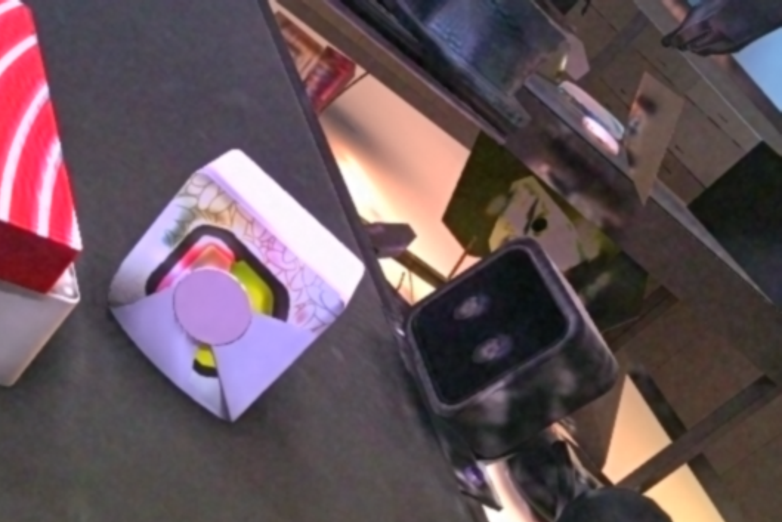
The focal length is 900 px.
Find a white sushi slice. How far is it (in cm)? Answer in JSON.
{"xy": [232, 278], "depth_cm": 16.8}
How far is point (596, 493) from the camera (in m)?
0.224
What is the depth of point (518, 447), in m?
0.256
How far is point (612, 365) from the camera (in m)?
0.241
